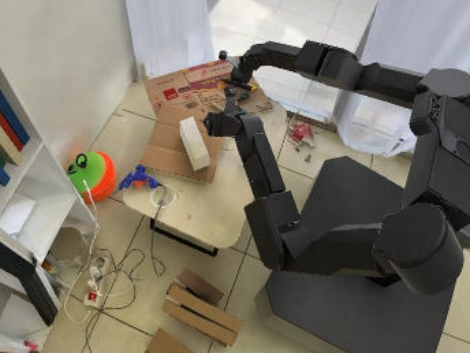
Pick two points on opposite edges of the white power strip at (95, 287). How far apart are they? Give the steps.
Physical size ≈ 17.5 cm
Edge pixels: (91, 306), (102, 257)
Size in the image = √((102 − 91)² + (306 − 257)²) = 50 px
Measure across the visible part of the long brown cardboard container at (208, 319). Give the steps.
Physical size ≈ 24.4 cm
Edge pixels: (166, 297), (237, 334)
Size in the image = √((237 − 166)² + (334 − 297)²) = 80 px
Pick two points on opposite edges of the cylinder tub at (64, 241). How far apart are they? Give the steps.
Physical size ≈ 12.3 cm
Edge pixels: (59, 262), (81, 234)
Size in the image = √((81 − 59)² + (262 − 234)²) = 36 px
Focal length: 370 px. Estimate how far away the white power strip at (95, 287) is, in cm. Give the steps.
Depth = focal length × physical size / size in the image = 370 × 17.5 / 50 = 129.5 cm
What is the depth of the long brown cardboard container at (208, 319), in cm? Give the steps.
Depth = focal length × physical size / size in the image = 370 × 24.4 / 80 = 112.8 cm
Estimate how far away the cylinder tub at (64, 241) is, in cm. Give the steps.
Depth = focal length × physical size / size in the image = 370 × 12.3 / 36 = 126.4 cm
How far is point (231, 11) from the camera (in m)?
2.17
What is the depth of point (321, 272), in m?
0.71
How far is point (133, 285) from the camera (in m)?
1.25
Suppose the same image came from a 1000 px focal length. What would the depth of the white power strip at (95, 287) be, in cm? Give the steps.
Depth = focal length × physical size / size in the image = 1000 × 17.5 / 50 = 350.0 cm
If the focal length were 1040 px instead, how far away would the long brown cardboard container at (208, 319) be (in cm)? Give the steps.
Depth = focal length × physical size / size in the image = 1040 × 24.4 / 80 = 317.2 cm
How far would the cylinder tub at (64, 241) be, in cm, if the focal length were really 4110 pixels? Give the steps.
Depth = focal length × physical size / size in the image = 4110 × 12.3 / 36 = 1404.2 cm
